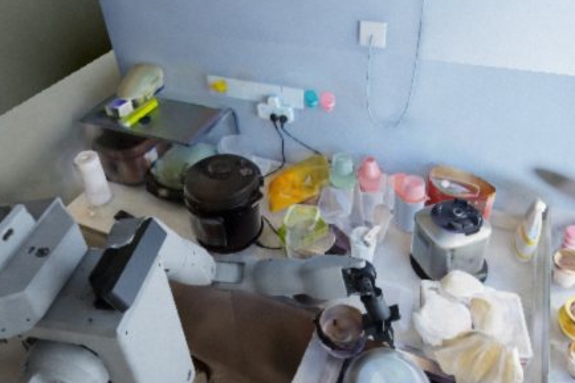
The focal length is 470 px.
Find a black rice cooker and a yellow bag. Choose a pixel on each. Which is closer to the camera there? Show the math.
Black rice cooker: pixel (248, 227), depth ≈ 170.0 cm
Yellow bag: pixel (314, 171), depth ≈ 189.6 cm
Depths: 170.0 < 189.6
Closer to the camera: black rice cooker
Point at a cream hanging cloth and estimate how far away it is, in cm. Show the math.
Location: (486, 371)
Edge pixels: (439, 364), (520, 364)
Size in pixels = 520 − 439 = 81 px
Actual size ≈ 19.0 cm
Depth = focal length × actual size ÷ size in pixels = 470 × 19.0 ÷ 81 = 110.2 cm
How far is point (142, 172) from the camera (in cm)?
209.6
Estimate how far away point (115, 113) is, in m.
1.95
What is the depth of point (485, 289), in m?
1.39
